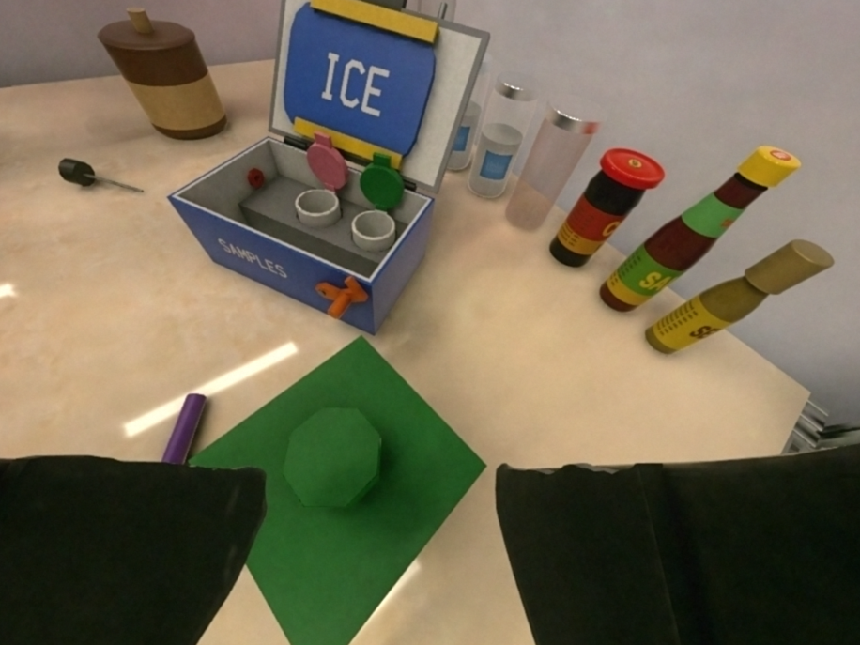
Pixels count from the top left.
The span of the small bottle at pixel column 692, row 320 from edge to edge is 44 mm.
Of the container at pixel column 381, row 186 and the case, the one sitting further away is the container.
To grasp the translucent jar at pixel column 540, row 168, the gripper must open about 60 mm.
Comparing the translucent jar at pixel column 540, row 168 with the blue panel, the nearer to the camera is the blue panel.
